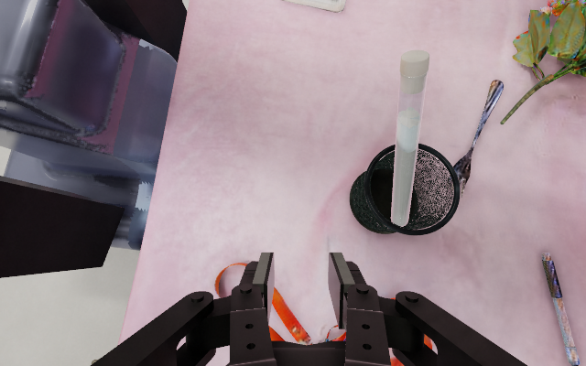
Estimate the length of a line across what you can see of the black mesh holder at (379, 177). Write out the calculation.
Actual size ≈ 12.5 cm
Opposite edges: (350, 189), (460, 189)
Apparent size = 460 - 350 = 110 px
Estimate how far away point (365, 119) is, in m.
0.413
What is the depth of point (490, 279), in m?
0.371
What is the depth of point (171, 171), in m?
0.402
